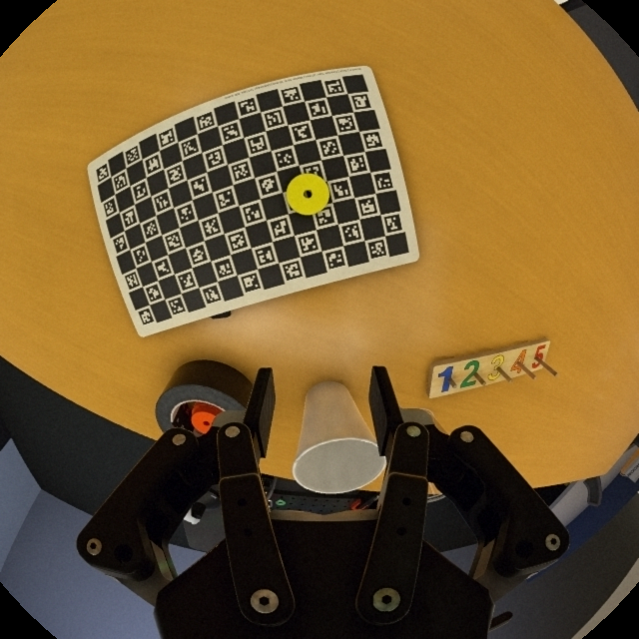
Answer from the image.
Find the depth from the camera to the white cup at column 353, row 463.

27.9 cm, roughly.

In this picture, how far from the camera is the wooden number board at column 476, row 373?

It's 32.7 cm away.

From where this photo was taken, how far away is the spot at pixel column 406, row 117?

It's 21.7 cm away.

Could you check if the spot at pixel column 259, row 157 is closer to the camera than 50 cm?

Yes

